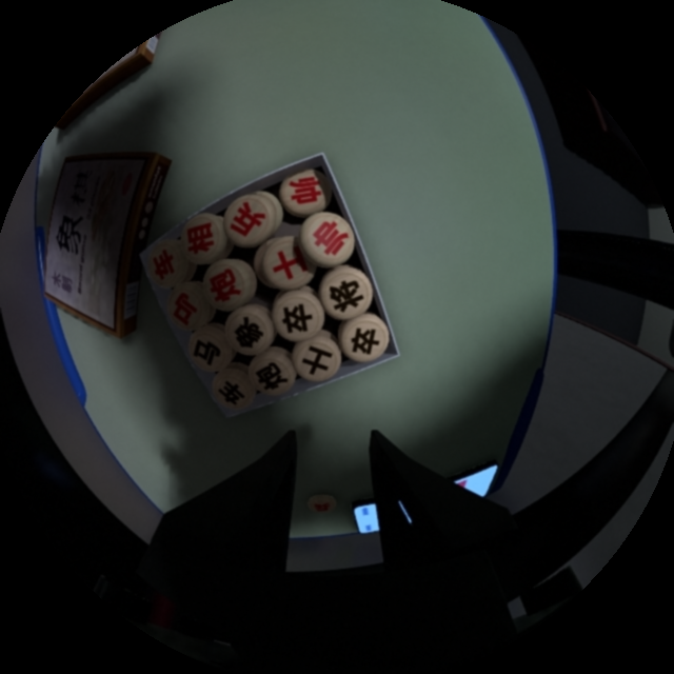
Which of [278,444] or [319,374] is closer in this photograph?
[278,444]

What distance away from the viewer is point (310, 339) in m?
0.12

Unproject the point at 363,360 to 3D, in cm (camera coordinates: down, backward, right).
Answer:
(1.3, -12.8, 1.4)

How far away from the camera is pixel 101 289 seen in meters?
0.10

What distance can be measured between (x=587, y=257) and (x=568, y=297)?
1073 millimetres

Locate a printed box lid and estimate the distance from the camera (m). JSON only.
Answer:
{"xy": [92, 214], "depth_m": 0.082}

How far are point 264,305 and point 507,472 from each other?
32.4cm

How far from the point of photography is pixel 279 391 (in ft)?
0.43

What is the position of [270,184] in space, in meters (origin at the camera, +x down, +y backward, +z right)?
(-0.080, -0.107, -0.035)

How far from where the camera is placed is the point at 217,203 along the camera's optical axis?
0.10m

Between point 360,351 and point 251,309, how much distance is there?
60mm

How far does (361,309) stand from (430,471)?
3.13 inches

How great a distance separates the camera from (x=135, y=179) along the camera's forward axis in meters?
0.08

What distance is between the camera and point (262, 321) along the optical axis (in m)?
0.12

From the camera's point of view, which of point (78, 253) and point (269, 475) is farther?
point (78, 253)

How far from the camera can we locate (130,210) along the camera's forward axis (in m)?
0.09

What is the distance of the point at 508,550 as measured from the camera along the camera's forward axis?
16.2cm
